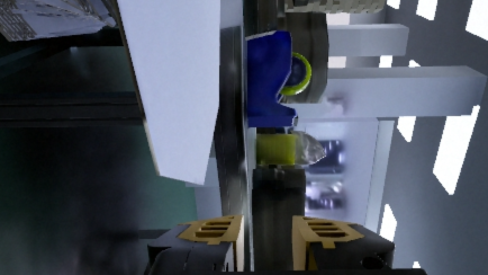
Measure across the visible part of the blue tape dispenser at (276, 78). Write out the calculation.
Real size ≈ 13.6 cm
Edge pixels: (247, 78), (310, 78)
Apparent size = 310 - 247 = 63 px
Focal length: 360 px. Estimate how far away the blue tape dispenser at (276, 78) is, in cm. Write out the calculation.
Distance from the camera = focal length * real size / apparent size = 360 * 13.6 / 63 = 77.7 cm
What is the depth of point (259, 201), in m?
0.919
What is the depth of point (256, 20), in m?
0.650
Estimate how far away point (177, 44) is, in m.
0.248
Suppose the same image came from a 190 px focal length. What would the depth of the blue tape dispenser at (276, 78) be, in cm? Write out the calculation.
Distance from the camera = focal length * real size / apparent size = 190 * 13.6 / 63 = 41.0 cm
